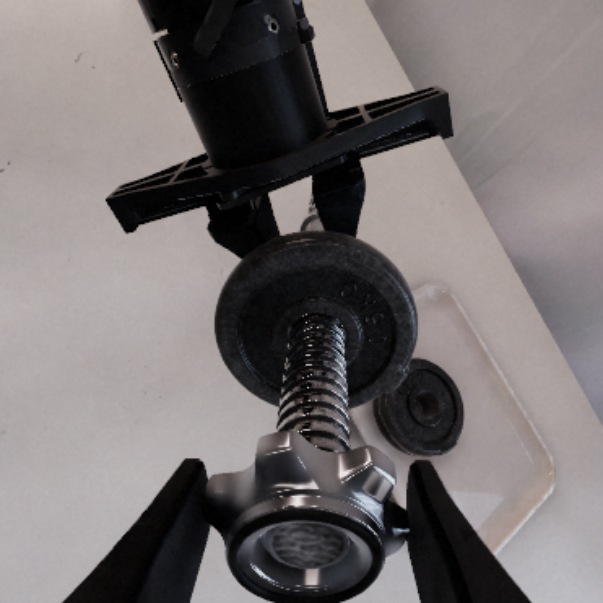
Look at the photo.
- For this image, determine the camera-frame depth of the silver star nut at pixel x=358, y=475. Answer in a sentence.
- Along the camera's viewing axis, the silver star nut at pixel x=358, y=475 is 9.9 centimeters out.
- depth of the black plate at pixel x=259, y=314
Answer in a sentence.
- The camera sees the black plate at pixel x=259, y=314 at a depth of 18.7 centimeters.
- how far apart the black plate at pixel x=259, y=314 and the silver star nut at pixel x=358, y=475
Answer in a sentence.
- The actual distance between the black plate at pixel x=259, y=314 and the silver star nut at pixel x=358, y=475 is close to 10.0 centimeters.
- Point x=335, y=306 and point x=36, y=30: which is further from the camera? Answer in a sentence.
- Of the pair point x=335, y=306 and point x=36, y=30, the one farther out is point x=36, y=30.
